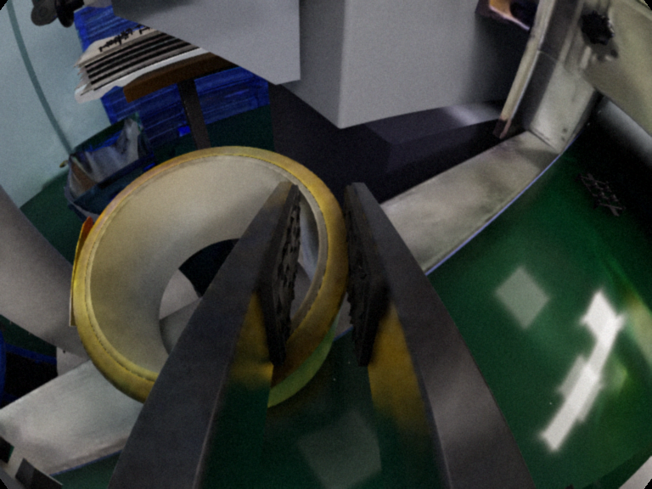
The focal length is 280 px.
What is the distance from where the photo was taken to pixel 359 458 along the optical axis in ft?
0.279

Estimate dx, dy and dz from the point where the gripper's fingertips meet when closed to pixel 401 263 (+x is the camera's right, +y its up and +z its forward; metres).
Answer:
(0.014, -0.012, -0.047)

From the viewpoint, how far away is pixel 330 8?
18.5 cm

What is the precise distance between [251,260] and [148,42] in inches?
20.97

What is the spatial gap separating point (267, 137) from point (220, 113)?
457 mm

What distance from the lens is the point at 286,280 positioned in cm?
5.3

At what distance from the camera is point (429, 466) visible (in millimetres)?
18

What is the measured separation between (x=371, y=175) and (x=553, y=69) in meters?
0.257

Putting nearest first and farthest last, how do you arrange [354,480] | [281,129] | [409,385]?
[409,385] < [354,480] < [281,129]

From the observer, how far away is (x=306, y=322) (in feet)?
0.206

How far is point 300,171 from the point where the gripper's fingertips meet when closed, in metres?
0.017

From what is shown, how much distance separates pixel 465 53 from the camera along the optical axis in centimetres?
26.8

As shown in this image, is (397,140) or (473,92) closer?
(397,140)

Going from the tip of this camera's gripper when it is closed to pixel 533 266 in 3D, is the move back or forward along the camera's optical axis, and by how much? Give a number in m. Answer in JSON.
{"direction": "forward", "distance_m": 0.048}

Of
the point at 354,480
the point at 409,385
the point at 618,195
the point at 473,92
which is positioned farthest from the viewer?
the point at 473,92

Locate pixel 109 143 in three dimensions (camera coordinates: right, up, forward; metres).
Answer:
(-0.829, 0.389, 0.783)

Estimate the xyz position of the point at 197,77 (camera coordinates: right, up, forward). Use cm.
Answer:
(-25.6, 33.2, 44.0)

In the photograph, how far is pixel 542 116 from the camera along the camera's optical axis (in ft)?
0.730

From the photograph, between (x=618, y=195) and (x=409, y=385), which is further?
(x=618, y=195)

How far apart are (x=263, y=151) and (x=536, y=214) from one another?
196 mm

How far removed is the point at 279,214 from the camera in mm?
62

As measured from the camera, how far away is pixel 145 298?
101 mm

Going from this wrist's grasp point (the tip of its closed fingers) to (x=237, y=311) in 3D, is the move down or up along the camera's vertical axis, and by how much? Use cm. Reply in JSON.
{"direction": "down", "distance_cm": 1.8}

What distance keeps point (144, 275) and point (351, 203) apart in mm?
93

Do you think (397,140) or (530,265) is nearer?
(530,265)

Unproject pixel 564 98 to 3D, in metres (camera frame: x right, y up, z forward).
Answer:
(0.255, 0.156, 0.188)

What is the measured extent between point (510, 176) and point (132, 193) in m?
0.247
